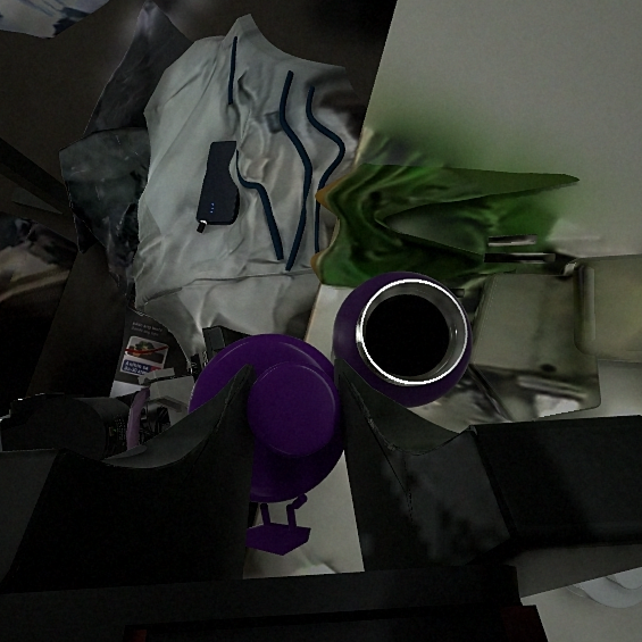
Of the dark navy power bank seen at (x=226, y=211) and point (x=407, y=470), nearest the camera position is point (x=407, y=470).
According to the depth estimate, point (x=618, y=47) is 579 mm from the camera.
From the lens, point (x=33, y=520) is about 33 mm away.
